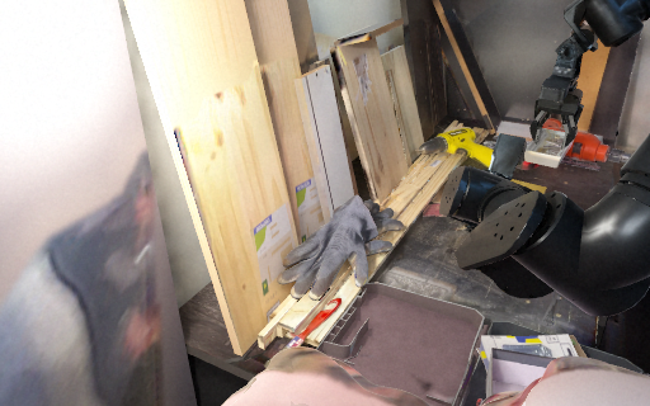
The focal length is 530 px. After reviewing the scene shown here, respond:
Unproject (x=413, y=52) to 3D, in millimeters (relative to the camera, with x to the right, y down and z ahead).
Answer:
(224, -382, 1336)

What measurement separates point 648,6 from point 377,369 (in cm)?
85.9

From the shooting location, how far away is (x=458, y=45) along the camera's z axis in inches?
57.21

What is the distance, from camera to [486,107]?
1505mm

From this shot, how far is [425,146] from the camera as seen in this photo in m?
1.280

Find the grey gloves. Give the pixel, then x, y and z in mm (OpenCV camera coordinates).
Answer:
(329,246), at (7, 73, 881)

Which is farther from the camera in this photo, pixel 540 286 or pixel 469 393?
pixel 469 393

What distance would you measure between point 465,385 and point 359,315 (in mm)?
210

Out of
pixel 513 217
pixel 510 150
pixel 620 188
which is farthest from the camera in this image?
pixel 510 150

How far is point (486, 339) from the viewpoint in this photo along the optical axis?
2.437ft

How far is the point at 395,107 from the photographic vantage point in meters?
1.249

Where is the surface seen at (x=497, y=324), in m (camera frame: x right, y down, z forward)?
(0.259, 0.182, 0.792)

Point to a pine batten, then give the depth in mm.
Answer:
[444,175], 1228 mm

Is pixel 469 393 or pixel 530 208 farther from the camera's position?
pixel 469 393

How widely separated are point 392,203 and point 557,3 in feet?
2.718

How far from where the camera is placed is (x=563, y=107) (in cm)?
113.9

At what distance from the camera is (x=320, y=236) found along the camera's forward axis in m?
0.898

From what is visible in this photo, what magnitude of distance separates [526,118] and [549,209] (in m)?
1.149

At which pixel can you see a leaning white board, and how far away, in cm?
[312, 95], 89.5 cm

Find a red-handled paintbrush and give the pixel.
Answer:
[323, 319]

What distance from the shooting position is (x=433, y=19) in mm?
1493
